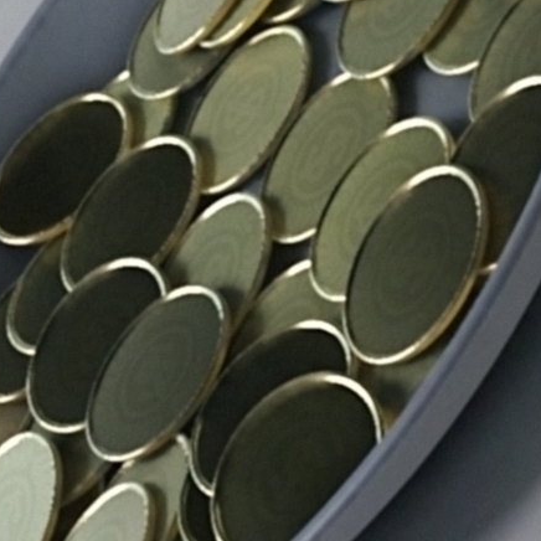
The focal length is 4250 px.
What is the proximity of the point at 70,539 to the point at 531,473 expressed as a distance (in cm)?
11.2

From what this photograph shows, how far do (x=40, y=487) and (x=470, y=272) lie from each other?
0.107 m

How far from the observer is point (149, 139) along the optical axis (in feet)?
2.483

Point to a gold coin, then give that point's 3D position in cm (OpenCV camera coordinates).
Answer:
[431,212], at (2.5, -0.9, 66.5)

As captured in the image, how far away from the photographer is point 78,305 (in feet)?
2.430

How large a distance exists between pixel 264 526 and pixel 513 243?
2.58 inches

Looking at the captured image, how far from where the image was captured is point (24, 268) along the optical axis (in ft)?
2.572

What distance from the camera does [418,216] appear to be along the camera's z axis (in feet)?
2.188

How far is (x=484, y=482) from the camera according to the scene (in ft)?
2.076

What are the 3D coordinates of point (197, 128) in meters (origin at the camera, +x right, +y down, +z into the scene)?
(-0.013, -0.025, 0.752)

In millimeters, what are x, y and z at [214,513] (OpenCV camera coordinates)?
(-9, 38, 664)

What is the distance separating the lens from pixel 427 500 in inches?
25.30

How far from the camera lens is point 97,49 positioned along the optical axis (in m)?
0.793

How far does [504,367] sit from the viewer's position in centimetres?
64.4
